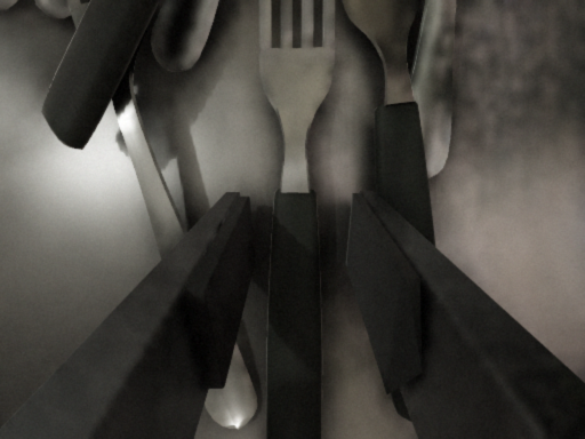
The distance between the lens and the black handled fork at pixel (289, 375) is 75mm.
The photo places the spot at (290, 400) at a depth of 75mm.
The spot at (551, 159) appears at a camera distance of 83mm.
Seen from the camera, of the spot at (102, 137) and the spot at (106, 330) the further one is the spot at (102, 137).
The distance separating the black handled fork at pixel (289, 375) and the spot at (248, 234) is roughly 44mm.
